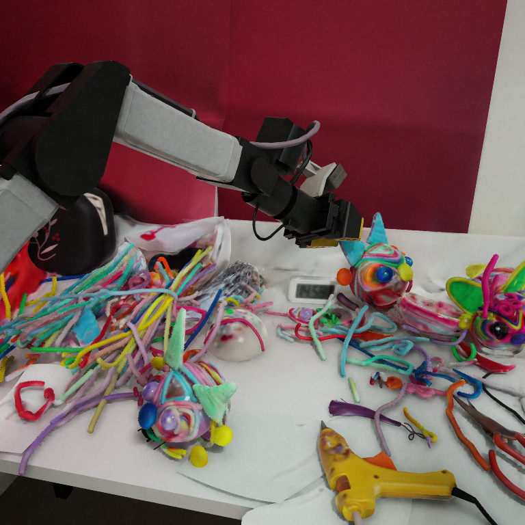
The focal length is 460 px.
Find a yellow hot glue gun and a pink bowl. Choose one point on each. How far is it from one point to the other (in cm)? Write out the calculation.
Yellow hot glue gun: at (353, 473), depth ≈ 42.2 cm
Pink bowl: at (425, 314), depth ≈ 66.2 cm
Difference in the image plane ≈ 19.3 cm
Depth difference = 66.2 − 42.2 = 24.0 cm
Distance = √(difference in the image plane² + depth difference²) = √(19.3² + 24.0²) = 30.8 cm
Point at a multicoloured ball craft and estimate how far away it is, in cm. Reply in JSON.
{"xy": [184, 399], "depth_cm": 45.2}
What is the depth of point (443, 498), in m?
0.410
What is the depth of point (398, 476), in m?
0.419
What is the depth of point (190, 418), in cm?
44.4
